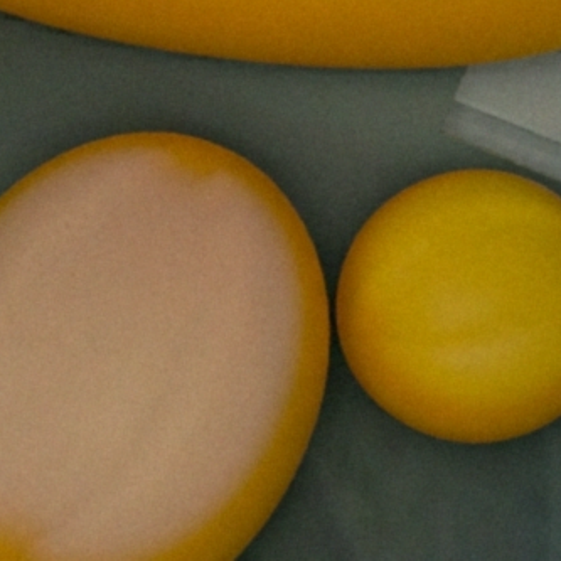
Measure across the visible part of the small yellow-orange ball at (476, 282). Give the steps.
Actual size ≈ 6.1 cm
Endpoints: (476, 170), (476, 442)
Size in the image = 442 - 170 = 272 px
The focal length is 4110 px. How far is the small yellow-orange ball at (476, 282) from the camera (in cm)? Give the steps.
Depth = focal length × actual size / size in the image = 4110 × 6.1 / 272 = 92.2 cm
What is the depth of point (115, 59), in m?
0.957
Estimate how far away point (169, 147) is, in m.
0.918
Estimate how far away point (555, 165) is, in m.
0.965
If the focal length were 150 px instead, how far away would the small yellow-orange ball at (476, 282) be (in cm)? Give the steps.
Depth = focal length × actual size / size in the image = 150 × 6.1 / 272 = 3.4 cm
